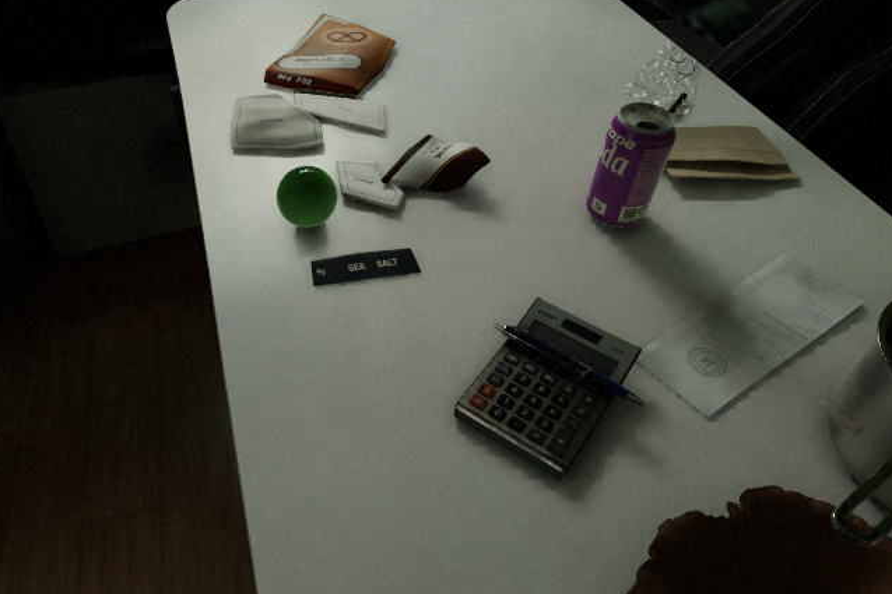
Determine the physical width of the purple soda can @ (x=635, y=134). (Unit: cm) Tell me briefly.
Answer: Probably around 6.5 centimeters.
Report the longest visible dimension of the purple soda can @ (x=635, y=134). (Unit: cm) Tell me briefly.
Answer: 13.1 centimeters.
